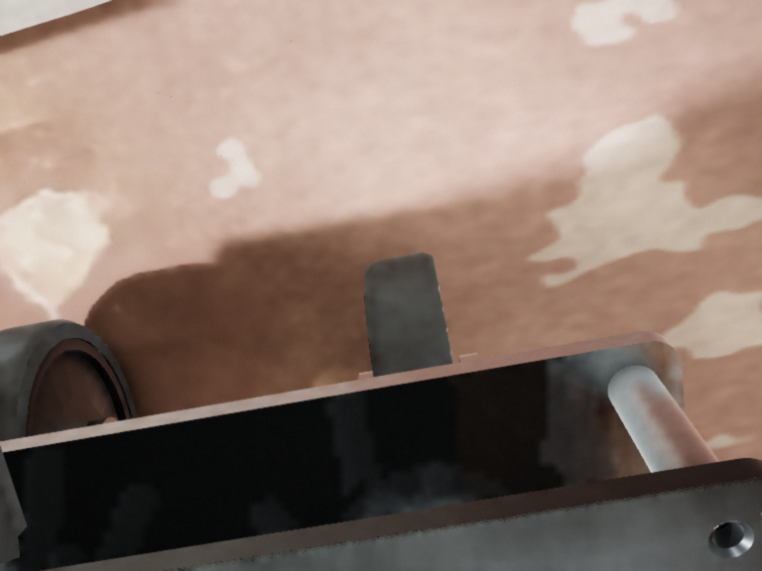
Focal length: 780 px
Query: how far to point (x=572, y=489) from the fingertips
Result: Something like 17.1 cm.
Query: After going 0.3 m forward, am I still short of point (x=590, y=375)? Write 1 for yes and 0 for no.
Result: 0
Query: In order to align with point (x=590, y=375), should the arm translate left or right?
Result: Right, as far as I can tell.
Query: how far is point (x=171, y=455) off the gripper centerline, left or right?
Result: 8.4 cm to the left or so.
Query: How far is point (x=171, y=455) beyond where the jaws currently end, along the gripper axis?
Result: About 20.9 cm along the axis.
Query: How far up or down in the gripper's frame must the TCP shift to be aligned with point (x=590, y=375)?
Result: It's 10.7 cm down.
